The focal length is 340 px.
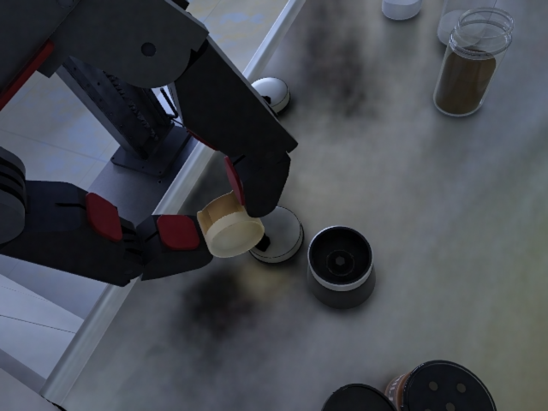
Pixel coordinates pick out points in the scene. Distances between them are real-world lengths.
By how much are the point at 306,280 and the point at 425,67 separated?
0.30m

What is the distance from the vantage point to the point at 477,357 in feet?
0.85

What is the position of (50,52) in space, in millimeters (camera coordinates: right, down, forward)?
(-80, -55, 122)

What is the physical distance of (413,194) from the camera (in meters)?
0.33

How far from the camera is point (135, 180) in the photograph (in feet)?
3.06

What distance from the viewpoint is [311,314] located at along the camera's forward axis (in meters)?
0.30

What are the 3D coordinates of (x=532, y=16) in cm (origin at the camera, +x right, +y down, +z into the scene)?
(32.4, -23.7, 42.3)

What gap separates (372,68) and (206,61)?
1.109 feet

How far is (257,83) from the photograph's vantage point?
0.43 meters

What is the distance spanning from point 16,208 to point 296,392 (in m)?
0.23

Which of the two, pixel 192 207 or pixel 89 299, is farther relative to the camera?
pixel 89 299

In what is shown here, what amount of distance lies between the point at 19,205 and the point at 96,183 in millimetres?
867

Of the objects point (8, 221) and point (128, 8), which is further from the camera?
point (8, 221)

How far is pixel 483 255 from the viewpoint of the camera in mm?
294

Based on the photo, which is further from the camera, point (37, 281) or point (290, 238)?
point (37, 281)

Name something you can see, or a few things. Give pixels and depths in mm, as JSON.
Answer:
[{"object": "beige cap", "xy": [236, 234], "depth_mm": 275}]

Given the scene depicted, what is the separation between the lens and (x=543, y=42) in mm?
399

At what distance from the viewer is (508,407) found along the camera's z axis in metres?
0.24
